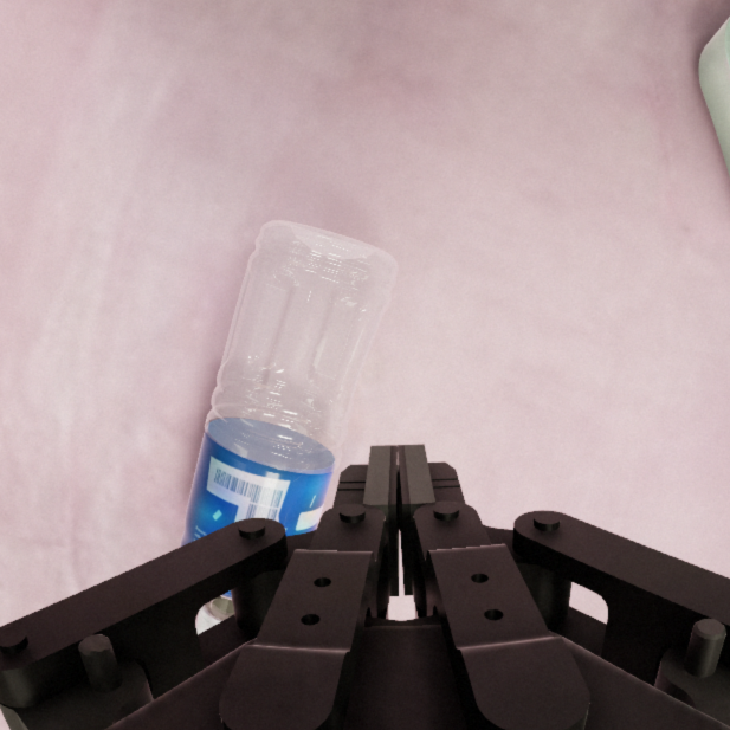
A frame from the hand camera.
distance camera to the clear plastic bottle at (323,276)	0.245 m
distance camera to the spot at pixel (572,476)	0.317 m
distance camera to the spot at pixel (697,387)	0.309 m
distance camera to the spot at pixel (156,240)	0.306 m
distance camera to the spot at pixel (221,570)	0.097 m
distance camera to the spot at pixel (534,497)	0.319 m
